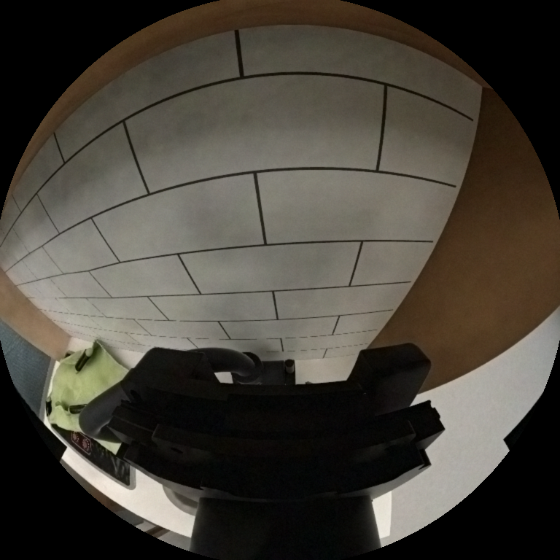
* **the surface at (290, 344) from fingertips, gripper axes:** Right: 0.7 cm, up: 0.2 cm, forward: 5.6 cm
* **L/R of the surface at (370, 343) w.r.t. gripper:** Right
* **the surface at (275, 372) lateral offset from jaws:** Left: 0.8 cm
* **the surface at (370, 343) ahead of fingertips along the gripper's pointing direction:** 6.4 cm
